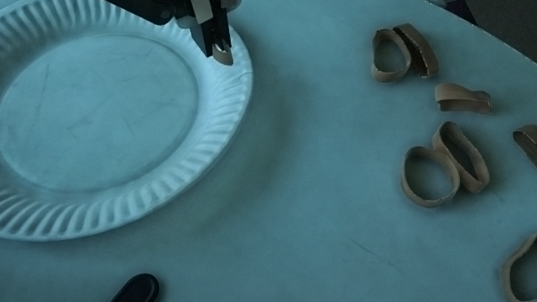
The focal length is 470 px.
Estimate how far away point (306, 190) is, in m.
0.32
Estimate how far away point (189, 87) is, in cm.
35.6
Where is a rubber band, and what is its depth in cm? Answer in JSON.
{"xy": [458, 139], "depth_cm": 34.4}
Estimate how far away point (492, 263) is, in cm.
30.1
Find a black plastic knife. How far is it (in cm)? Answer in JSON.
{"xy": [142, 285], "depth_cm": 27.5}
